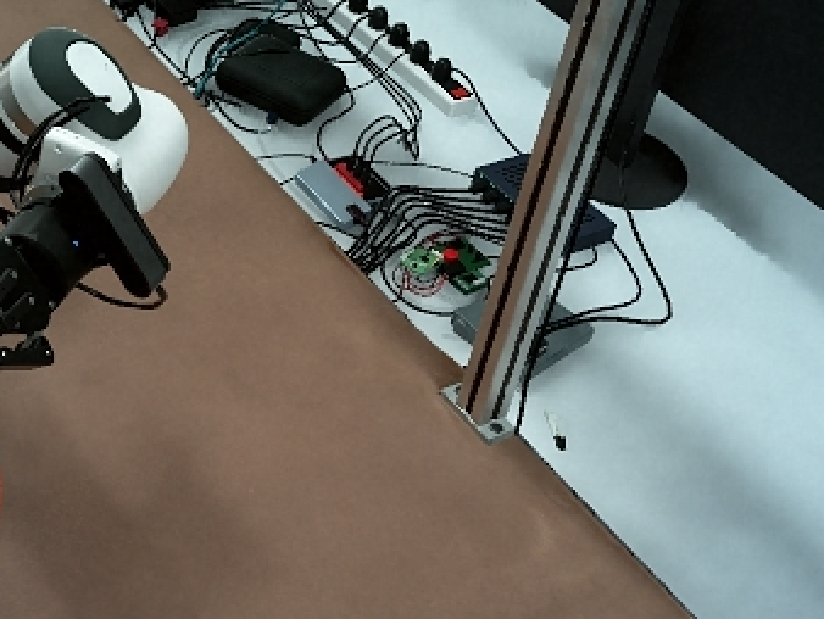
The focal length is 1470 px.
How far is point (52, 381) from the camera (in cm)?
149.6
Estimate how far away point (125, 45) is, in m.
2.026
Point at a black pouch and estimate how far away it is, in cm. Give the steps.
Pixel: (303, 96)
Endpoints: (231, 56), (333, 104)
Apparent size = √((333 - 231)² + (104 - 56)²) = 113 px
Real size ≈ 14.9 cm
Depth = focal length × real size / apparent size = 1470 × 14.9 / 113 = 193.8 cm
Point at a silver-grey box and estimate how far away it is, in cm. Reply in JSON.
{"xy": [330, 181], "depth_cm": 181.7}
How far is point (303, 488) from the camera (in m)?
1.431
